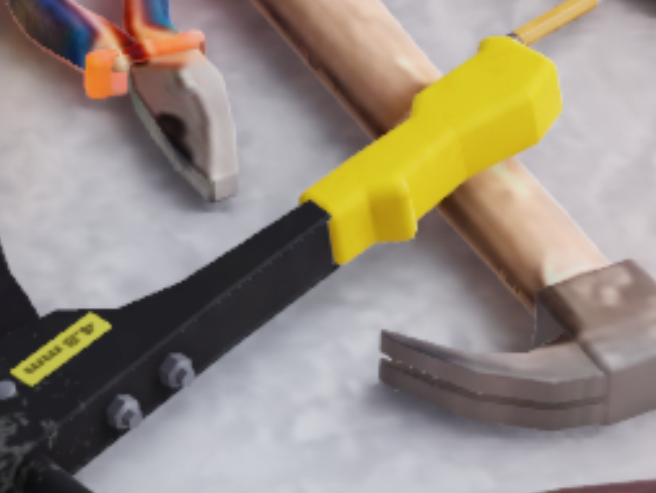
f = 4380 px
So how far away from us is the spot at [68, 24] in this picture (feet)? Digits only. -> 5.0
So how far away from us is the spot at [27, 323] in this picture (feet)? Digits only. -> 4.6
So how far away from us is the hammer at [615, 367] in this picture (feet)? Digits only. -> 4.5
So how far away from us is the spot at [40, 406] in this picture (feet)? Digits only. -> 4.4
